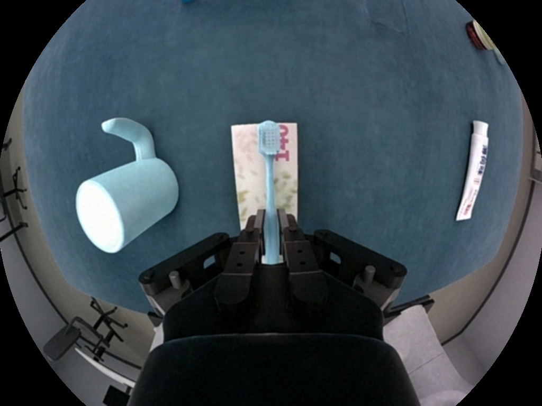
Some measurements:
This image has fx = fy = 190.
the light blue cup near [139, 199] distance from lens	140 mm
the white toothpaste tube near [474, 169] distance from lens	179 mm
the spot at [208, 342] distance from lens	25 mm
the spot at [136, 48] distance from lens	144 mm
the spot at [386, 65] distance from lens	159 mm
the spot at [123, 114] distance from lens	176 mm
